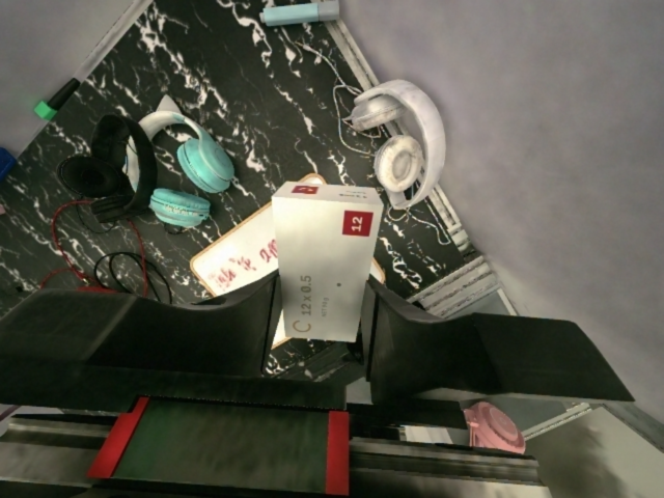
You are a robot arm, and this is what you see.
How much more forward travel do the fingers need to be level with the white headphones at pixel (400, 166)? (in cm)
24.7 cm along the approach axis.
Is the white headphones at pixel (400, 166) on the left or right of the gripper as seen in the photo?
Pretty sure it's right.
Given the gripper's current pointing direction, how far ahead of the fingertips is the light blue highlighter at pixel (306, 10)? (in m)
Roughly 0.410 m ahead of the tips.
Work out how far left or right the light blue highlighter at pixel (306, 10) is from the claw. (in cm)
Should be 5.9 cm to the left.
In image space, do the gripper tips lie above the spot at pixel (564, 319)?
Yes.
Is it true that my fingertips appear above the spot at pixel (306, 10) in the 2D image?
No.
